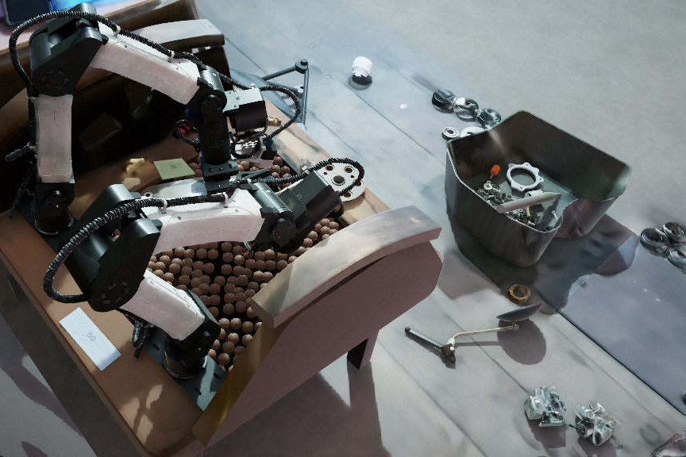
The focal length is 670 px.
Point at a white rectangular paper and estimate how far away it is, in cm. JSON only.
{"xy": [90, 338], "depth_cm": 113.5}
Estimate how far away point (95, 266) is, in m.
0.770
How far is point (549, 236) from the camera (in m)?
1.750
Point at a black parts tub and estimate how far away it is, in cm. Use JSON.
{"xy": [560, 156], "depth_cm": 202.9}
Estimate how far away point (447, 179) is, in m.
1.963
